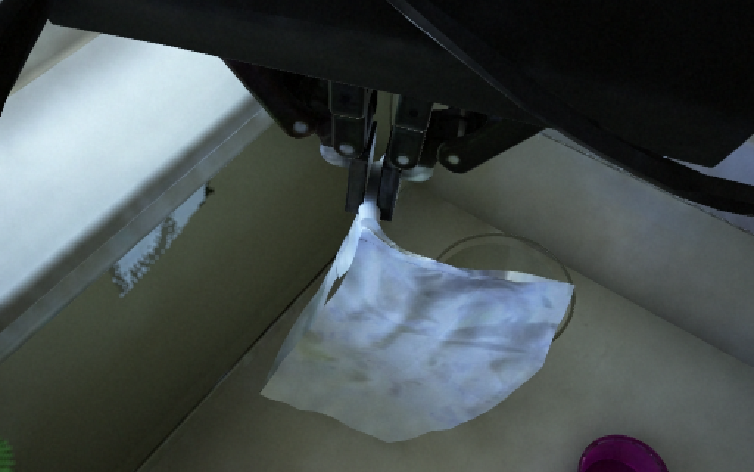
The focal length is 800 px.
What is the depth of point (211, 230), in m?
0.47
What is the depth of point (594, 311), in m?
0.63
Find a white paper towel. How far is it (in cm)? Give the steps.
Location: (407, 368)
Edge pixels: (326, 275), (530, 377)
Span in pixels = sqrt((530 - 326)^2 + (377 - 275)^2) = 228 px
Physical span ≈ 11.3 cm
Depth = focal length * physical span / span in pixels = 800 * 11.3 / 228 = 39.6 cm
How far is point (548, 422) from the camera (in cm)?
57.0
